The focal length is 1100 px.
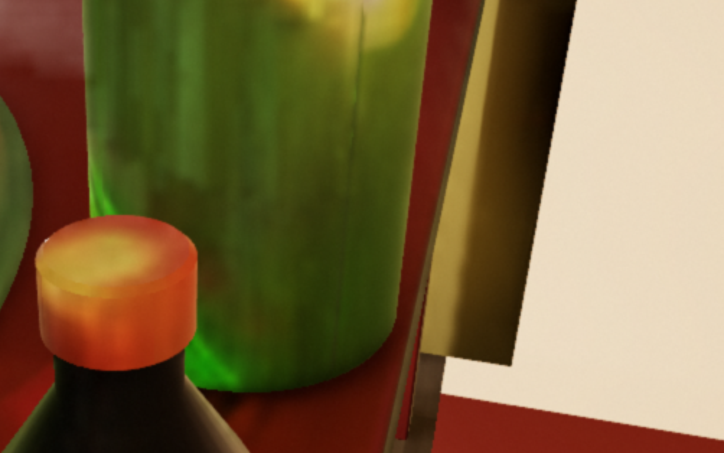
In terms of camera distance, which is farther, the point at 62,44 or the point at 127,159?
the point at 62,44

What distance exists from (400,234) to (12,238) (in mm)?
116

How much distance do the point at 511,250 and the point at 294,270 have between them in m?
1.370

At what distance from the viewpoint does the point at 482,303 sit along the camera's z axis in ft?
5.411

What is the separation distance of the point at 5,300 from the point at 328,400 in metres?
0.094

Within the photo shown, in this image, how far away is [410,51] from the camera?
245 mm

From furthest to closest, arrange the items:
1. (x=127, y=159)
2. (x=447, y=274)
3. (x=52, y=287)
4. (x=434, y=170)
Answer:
(x=447, y=274) → (x=434, y=170) → (x=127, y=159) → (x=52, y=287)

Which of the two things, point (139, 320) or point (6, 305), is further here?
point (6, 305)

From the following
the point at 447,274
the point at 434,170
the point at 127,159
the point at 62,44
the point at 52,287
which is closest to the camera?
the point at 52,287

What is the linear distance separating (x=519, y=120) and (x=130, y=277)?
1399 mm

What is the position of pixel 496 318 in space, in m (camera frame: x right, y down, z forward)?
(0.202, 0.137, 1.657)

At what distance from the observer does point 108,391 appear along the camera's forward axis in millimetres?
143

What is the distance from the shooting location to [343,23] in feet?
0.741

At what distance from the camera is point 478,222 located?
1588 mm

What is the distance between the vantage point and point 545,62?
4.803 feet

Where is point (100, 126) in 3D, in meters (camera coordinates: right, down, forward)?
(-0.060, -0.023, 0.249)

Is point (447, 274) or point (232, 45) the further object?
point (447, 274)

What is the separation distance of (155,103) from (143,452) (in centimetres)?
10.4

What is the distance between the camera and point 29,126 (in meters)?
0.391

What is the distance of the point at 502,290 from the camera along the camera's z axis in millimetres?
1634

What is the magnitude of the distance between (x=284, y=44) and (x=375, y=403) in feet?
0.304

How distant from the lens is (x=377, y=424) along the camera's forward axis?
259 millimetres

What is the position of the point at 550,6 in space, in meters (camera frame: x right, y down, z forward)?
(0.243, -0.285, 1.428)
